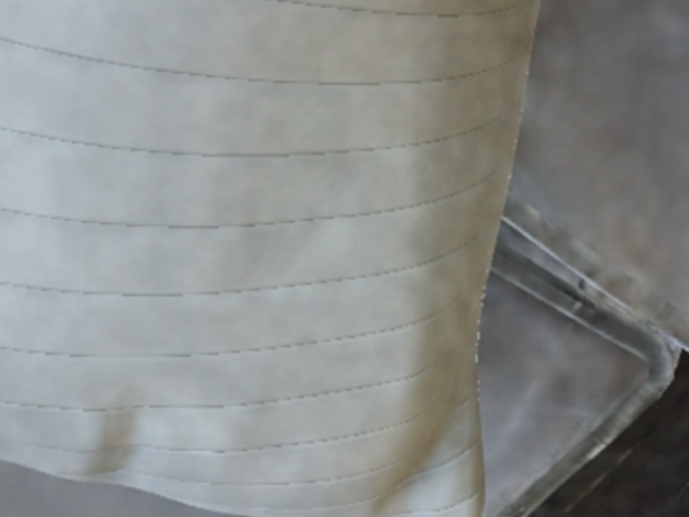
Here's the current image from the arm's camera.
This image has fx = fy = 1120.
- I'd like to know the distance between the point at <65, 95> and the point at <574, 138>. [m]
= 0.193
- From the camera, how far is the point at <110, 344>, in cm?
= 18.9
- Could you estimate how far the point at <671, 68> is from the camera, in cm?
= 31.0
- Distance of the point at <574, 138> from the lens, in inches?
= 12.8
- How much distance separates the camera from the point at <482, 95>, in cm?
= 21.1
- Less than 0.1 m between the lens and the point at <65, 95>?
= No
